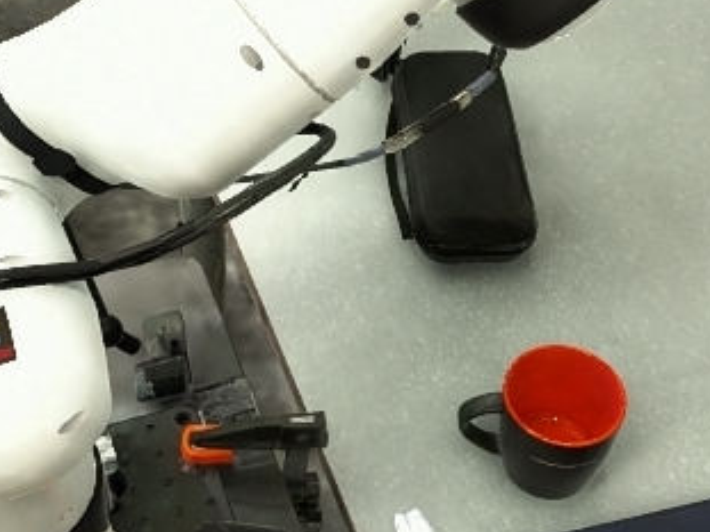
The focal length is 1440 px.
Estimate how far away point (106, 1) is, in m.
0.64
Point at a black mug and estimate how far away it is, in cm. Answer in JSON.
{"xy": [562, 453], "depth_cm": 100.9}
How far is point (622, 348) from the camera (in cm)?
117.2
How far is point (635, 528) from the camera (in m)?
1.03
